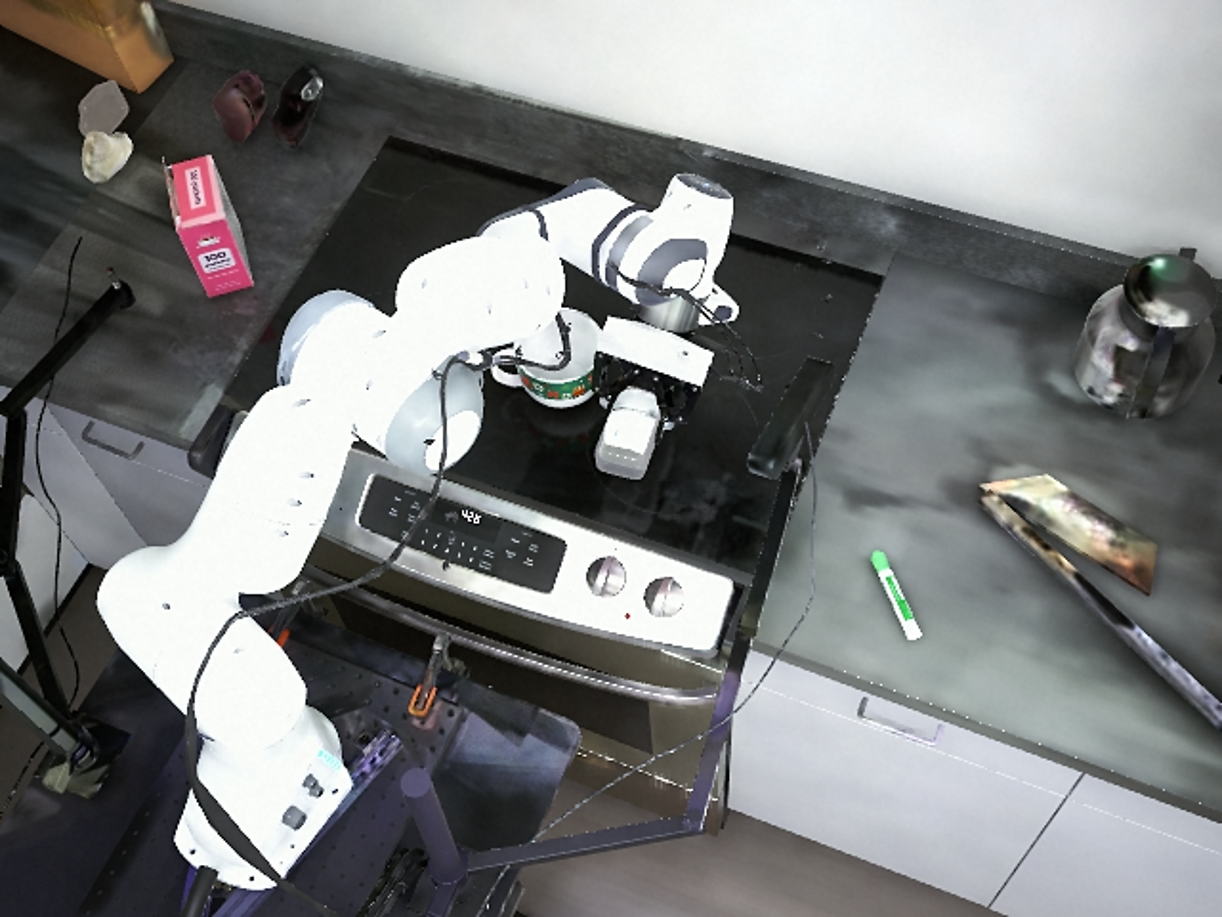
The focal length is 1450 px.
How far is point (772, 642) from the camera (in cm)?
178.6
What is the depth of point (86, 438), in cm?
211.4
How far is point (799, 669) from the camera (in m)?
1.86
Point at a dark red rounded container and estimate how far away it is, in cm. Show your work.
Pixel: (233, 104)
Edges: (222, 129), (258, 78)
Size in the image = sqrt((258 - 222)^2 + (129 - 78)^2) = 62 px
Physical size ≈ 9.8 cm
Depth = focal length * physical size / size in the image = 1450 * 9.8 / 62 = 229.2 cm
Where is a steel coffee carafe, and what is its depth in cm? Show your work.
Pixel: (1163, 325)
Edges: (1111, 412), (1193, 248)
Size in the image = sqrt((1193 - 1111)^2 + (412 - 248)^2) = 183 px
Physical size ≈ 23.3 cm
Depth = focal length * physical size / size in the image = 1450 * 23.3 / 183 = 184.6 cm
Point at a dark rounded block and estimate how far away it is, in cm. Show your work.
Pixel: (289, 109)
Edges: (282, 144), (309, 69)
Size in the image = sqrt((309 - 282)^2 + (144 - 69)^2) = 80 px
Physical size ≈ 12.9 cm
Depth = focal length * physical size / size in the image = 1450 * 12.9 / 80 = 233.8 cm
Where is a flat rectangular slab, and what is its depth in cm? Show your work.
Pixel: (1037, 491)
Edges: (1009, 479), (1153, 571)
Size in the image = sqrt((1153 - 1009)^2 + (571 - 479)^2) = 171 px
Physical size ≈ 20.7 cm
Depth = focal length * physical size / size in the image = 1450 * 20.7 / 171 = 175.5 cm
